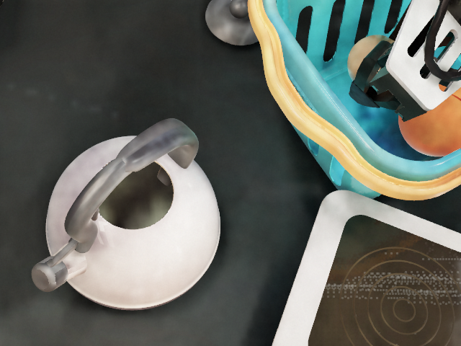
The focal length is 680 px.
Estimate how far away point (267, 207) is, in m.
0.519
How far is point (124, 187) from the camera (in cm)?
50.9
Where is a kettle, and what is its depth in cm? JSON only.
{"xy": [137, 189], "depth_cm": 51.0}
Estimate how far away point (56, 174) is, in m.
0.511
